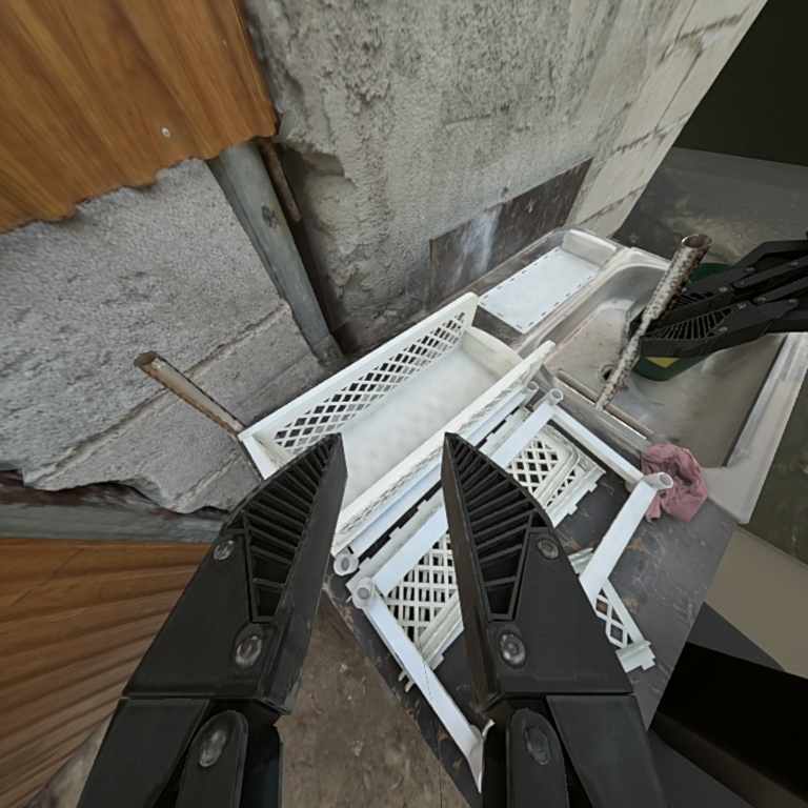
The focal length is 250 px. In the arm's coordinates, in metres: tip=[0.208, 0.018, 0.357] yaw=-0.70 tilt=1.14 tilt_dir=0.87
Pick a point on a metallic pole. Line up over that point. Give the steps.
Metallic pole: pixel (172, 375)
Spot straight below the gripper: (400, 522)
Gap right in the picture ≈ -0.170 m
Gap up in the picture ≈ 0.078 m
Picture right, in the arm's axes = (cos(yaw), sin(yaw)) = (cos(-0.70), sin(-0.70)) = (0.765, -0.644)
Picture up, in the arm's axes = (-sin(yaw), cos(yaw)) = (0.644, 0.765)
Move = gap right × picture right + gap up × picture up = -0.170 × (0.765, -0.644) + 0.078 × (0.644, 0.765) = (-0.080, 0.169) m
New position = tip + move = (0.208, 0.018) + (-0.080, 0.169) = (0.128, 0.187) m
Distance to move = √((-0.080)² + 0.169²) = 0.187 m
Lined up already (within 0.02 m)? 0.187 ≥ 0.02, so no
